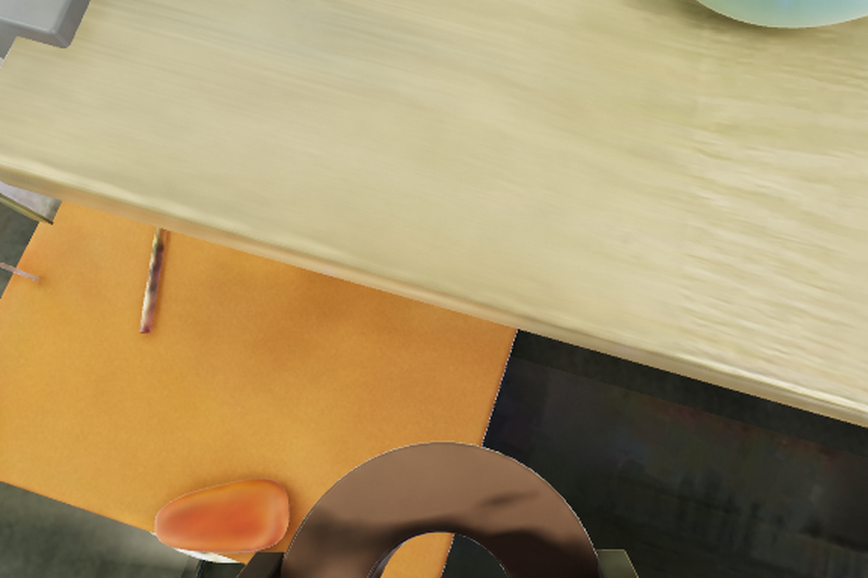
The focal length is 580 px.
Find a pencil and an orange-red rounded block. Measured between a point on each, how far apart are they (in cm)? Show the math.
Pencil: at (147, 311), depth ≈ 44.7 cm
Orange-red rounded block: at (230, 507), depth ≈ 40.2 cm
Gap in the image plane ≈ 16.0 cm
Depth gap = 44.7 - 40.2 = 4.5 cm
Total distance = √(gap in the image plane² + depth gap²) = √(16.0² + 4.5²) = 16.6 cm
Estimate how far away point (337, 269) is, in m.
0.241
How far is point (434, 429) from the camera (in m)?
0.435
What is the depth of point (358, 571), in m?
0.130
